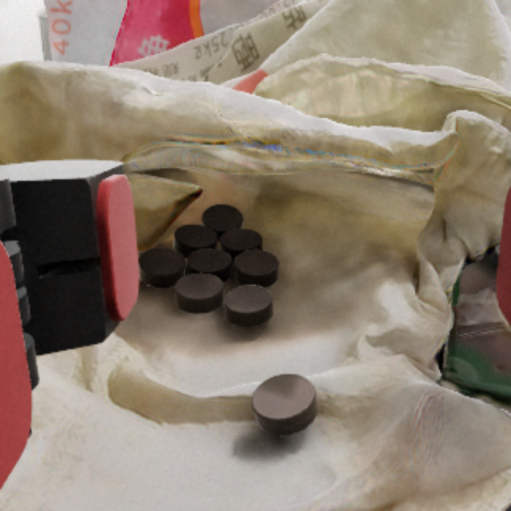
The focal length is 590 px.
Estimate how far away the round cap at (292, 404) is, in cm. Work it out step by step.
Actual size ≈ 3.4 cm
Opposite edges: (251, 404), (317, 404)
Apparent size = 317 − 251 = 66 px
Distance = focal length × actual size ÷ apparent size = 590 × 3.4 ÷ 66 = 30.4 cm
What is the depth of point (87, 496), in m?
0.27
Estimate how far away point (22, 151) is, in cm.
36.7
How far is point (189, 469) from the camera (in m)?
0.29
